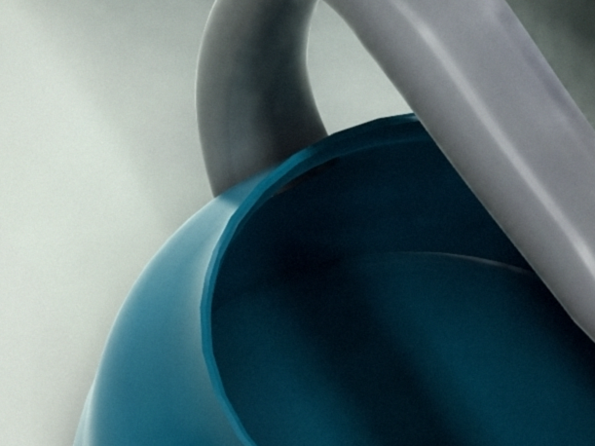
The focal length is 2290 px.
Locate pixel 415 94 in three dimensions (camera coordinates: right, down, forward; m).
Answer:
(0.015, -0.016, 0.290)

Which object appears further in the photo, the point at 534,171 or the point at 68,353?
the point at 68,353

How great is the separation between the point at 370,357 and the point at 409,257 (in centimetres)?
2.2

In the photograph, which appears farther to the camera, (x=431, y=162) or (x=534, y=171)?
(x=431, y=162)

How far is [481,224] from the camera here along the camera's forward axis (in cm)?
41.6

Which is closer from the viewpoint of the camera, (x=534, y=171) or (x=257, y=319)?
(x=534, y=171)

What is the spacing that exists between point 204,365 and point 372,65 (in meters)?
0.14

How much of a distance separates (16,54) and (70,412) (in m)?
0.08

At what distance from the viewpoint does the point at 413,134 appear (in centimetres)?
35.7

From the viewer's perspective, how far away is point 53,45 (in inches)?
17.77

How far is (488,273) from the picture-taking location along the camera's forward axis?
0.42 metres

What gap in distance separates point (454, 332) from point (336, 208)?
0.03 metres

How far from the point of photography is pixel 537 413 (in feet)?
1.33

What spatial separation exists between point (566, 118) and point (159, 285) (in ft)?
0.30

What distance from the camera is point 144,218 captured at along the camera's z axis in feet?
1.41

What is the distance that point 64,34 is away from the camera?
1.486 ft

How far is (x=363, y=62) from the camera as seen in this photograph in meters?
0.45

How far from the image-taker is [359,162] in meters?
0.39

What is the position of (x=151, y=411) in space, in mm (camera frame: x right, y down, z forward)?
(-22, 28, 340)

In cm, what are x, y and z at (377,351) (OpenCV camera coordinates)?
(1.4, 2.3, 41.3)

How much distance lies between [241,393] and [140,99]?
69 millimetres
